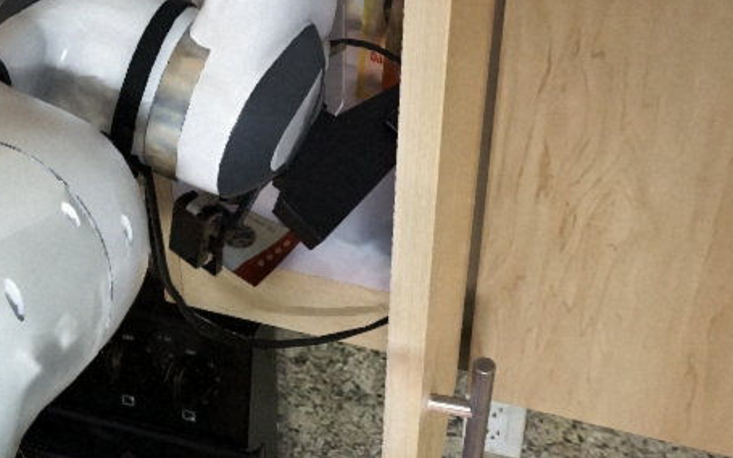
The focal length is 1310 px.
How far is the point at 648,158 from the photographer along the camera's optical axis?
2.665ft

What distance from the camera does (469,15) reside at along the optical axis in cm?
59.6

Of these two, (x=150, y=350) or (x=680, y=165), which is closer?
(x=680, y=165)

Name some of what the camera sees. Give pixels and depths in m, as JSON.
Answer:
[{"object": "cabinet door", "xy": [459, 58], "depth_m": 0.577}, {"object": "range knob", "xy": [192, 374], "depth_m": 1.395}]

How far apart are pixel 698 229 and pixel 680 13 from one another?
0.522ft

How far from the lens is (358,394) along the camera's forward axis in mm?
1523

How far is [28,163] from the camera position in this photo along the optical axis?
0.481 m

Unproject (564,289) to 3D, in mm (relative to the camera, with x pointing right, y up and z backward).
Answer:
(136, -42, -905)

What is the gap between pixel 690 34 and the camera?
74.7cm

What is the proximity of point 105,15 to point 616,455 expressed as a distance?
3.074 ft

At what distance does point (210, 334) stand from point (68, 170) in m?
0.342

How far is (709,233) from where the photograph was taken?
2.744 ft

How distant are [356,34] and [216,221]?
1.101ft

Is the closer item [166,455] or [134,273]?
[134,273]

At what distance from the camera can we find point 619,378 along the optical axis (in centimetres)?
94.6

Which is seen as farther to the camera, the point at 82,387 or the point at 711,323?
the point at 82,387

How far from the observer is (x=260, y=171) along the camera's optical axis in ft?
2.379

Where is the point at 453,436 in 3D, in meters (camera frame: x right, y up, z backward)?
(0.101, -0.240, -1.522)
